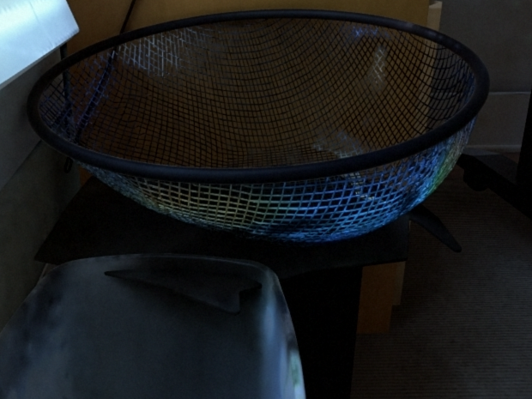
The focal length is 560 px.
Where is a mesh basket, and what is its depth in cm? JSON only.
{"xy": [92, 161], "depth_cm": 40.3}
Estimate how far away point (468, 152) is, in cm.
126.1
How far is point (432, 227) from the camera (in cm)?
55.3
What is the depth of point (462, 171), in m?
1.484
